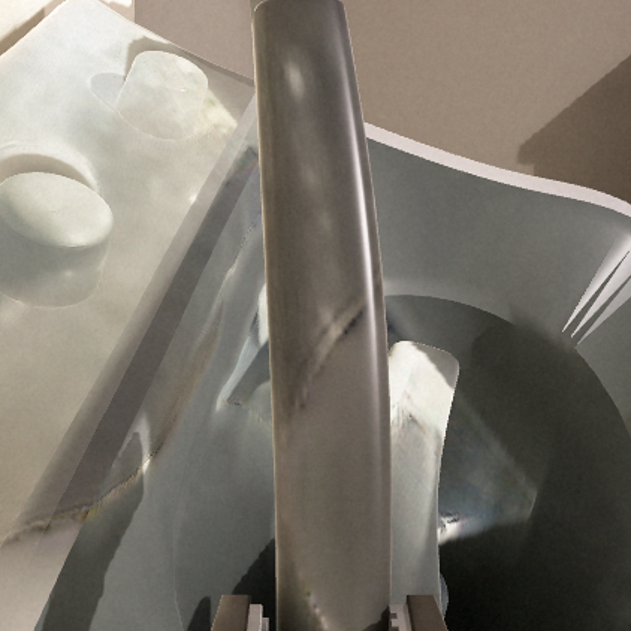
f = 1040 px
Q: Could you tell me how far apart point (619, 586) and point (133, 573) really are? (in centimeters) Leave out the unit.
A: 34.2
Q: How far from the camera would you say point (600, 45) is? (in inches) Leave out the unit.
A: 77.1
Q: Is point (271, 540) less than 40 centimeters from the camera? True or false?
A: False
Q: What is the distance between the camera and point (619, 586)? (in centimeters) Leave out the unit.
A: 66.7
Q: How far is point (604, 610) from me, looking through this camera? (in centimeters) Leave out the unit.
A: 69.1
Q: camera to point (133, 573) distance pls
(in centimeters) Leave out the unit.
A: 47.2
